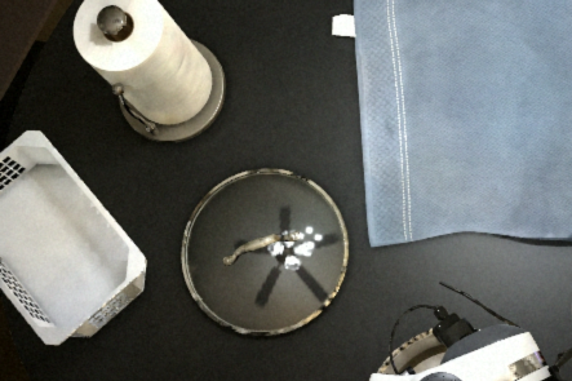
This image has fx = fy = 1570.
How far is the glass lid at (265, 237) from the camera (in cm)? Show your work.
True span ≈ 25.4 cm
Opposite edges: (265, 167), (265, 335)
Apparent span = 335 - 167 = 168 px
Distance from the camera = focal length * true span / apparent span = 1570 * 25.4 / 168 = 237.4 cm
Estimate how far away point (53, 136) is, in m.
2.446
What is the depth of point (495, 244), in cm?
230.6
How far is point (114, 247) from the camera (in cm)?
239.0
